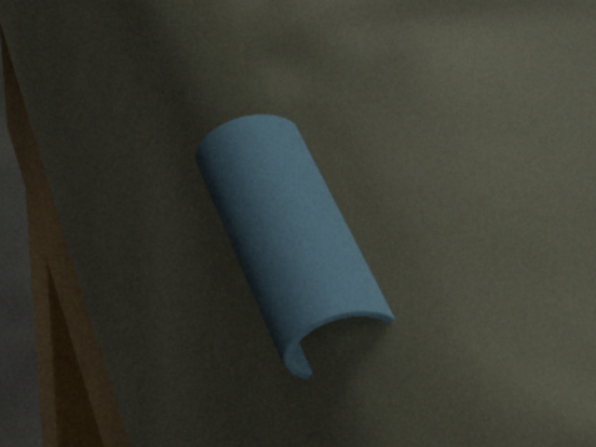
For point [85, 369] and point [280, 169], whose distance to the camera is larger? point [85, 369]
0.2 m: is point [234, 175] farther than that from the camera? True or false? true
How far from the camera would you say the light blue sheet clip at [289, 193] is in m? 0.280 m
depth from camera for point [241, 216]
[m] 0.279 m
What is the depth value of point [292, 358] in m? 0.262 m
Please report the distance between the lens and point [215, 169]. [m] 0.289 m
